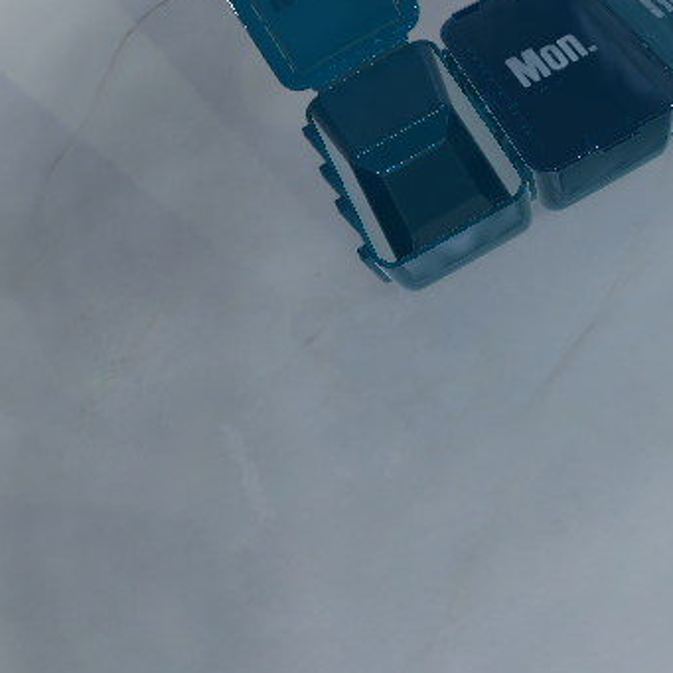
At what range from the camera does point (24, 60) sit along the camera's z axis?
0.669ft

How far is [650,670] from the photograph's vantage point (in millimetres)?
84

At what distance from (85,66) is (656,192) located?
179mm

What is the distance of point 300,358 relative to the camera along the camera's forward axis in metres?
0.12

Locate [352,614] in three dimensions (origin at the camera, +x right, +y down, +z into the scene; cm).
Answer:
(0.2, 5.1, 10.6)

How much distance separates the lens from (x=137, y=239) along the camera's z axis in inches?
5.89

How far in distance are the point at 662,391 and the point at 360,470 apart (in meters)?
0.06

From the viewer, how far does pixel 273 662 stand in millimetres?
109

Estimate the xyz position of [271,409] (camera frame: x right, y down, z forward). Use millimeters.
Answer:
(-13, 15, 123)

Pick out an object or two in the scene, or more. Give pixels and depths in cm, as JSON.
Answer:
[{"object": "teal pill organizer", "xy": [441, 166], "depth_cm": 12.1}]

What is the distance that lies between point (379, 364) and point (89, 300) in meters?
0.08

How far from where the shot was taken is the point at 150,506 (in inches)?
5.01

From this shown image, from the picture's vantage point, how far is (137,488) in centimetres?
13.0

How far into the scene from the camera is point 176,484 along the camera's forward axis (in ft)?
0.41

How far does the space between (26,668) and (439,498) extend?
112 mm

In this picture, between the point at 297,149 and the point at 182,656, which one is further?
the point at 297,149
